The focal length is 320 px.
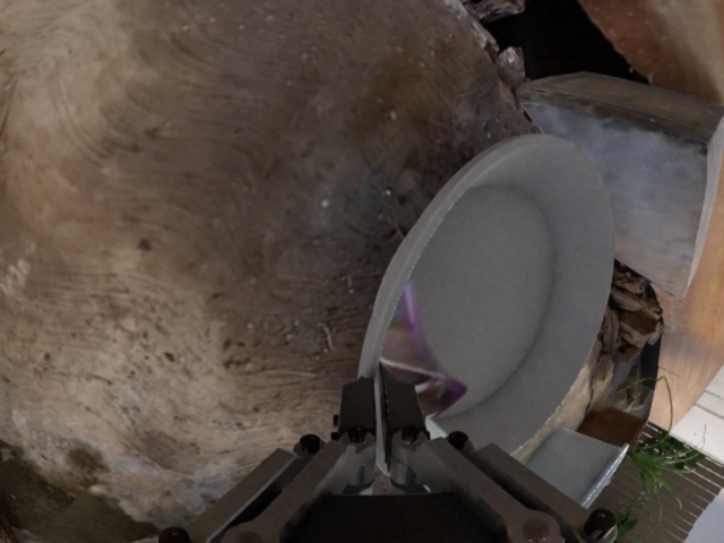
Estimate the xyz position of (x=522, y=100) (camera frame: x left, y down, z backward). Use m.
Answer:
(-0.146, -0.157, -0.241)

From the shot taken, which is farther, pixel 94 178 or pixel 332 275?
pixel 332 275

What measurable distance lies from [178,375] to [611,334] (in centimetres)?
72.9

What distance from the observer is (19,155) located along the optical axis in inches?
3.68

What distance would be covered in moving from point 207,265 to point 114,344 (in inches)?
3.01

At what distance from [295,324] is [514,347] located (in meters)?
0.18

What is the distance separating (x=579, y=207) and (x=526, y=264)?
2.41 inches

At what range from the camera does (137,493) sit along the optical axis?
0.17m

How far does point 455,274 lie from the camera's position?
193 millimetres

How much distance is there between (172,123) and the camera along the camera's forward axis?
0.13 m

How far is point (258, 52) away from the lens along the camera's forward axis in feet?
0.47

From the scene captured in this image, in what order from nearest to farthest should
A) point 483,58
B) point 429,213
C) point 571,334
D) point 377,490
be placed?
point 429,213 → point 483,58 → point 571,334 → point 377,490

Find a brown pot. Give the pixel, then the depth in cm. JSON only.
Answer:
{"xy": [601, 414], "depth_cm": 55.4}

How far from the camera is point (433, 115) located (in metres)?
0.20

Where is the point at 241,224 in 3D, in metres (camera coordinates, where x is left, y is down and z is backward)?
(0.065, -0.025, -0.165)

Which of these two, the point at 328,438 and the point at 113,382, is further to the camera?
the point at 328,438

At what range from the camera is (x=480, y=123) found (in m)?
0.22

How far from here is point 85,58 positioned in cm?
9.8
